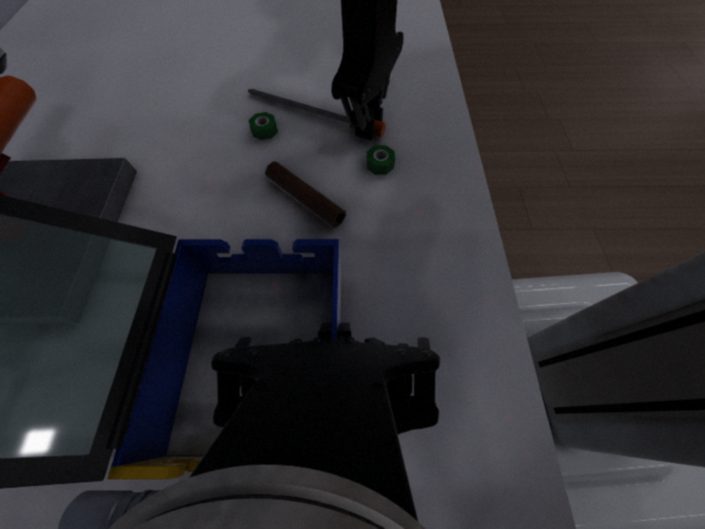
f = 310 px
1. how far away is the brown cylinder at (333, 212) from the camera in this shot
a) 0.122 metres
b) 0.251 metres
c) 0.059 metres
b) 0.251 metres
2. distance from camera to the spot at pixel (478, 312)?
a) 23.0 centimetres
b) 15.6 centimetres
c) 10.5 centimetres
a) 23.0 centimetres
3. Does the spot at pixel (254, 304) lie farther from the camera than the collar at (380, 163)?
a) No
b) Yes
a) No
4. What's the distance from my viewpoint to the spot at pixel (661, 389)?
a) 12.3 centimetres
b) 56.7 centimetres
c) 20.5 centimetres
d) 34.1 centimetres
d) 34.1 centimetres
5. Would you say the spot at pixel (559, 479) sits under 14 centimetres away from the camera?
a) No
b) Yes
a) No
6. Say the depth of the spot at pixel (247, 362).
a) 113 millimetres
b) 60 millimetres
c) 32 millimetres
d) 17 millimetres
a) 113 millimetres
